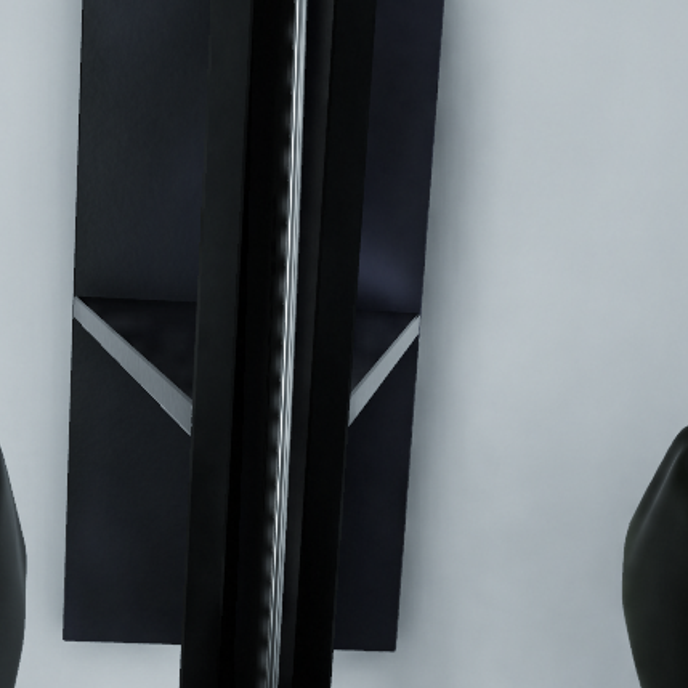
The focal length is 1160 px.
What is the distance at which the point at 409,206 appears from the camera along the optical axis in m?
0.262

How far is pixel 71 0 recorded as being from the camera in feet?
0.829

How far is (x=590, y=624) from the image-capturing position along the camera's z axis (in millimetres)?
289

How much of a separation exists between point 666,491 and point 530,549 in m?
0.191

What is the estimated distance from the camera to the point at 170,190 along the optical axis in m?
0.255

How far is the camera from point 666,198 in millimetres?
274

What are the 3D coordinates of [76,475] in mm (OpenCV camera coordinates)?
(-61, 30, 264)

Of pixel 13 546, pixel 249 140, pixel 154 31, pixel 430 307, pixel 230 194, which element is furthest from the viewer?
pixel 430 307

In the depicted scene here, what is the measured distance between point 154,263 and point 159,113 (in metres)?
0.033

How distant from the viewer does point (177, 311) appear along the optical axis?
0.795 feet

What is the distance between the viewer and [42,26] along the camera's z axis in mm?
253

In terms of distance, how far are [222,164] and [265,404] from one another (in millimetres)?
32

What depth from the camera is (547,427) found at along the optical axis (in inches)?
11.02

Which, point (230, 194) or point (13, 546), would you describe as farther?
point (230, 194)

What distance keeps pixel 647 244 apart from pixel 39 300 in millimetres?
142

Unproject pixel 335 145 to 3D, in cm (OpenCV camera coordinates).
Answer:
(-0.1, -2.4, 14.0)

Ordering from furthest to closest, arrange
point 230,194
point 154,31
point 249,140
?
1. point 154,31
2. point 249,140
3. point 230,194

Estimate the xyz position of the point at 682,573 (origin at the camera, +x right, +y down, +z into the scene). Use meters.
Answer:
(0.026, 0.018, 0.093)

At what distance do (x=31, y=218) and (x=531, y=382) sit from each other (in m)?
0.122

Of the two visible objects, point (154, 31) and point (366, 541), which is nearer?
point (154, 31)

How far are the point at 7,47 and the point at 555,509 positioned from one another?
16.7 cm

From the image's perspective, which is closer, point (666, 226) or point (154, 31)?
point (154, 31)

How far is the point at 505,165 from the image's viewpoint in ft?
0.882
